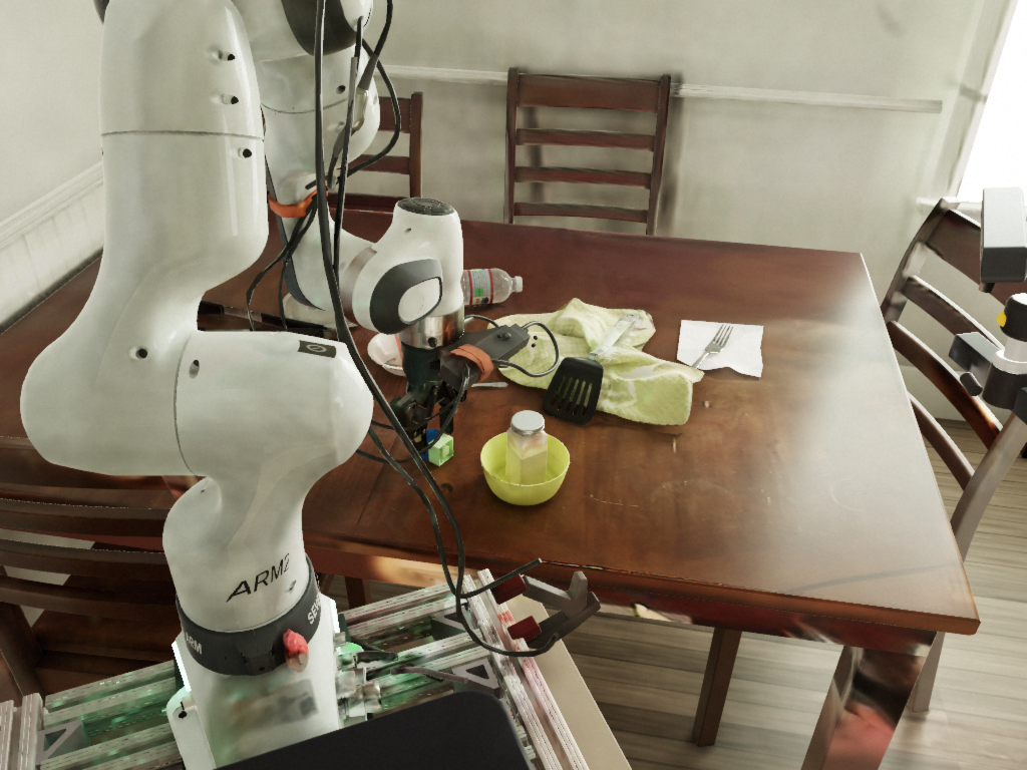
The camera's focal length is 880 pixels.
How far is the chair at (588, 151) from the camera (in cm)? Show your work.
Real size ≈ 41.0 cm
Endpoints: (505, 147), (663, 155)
Apparent size = √((663 - 505)² + (155 - 147)²) = 158 px
Depth = focal length · real size / apparent size = 880 · 41.0 / 158 = 228.4 cm
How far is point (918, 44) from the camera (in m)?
2.111
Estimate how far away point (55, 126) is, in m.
1.631
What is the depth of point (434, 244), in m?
1.024
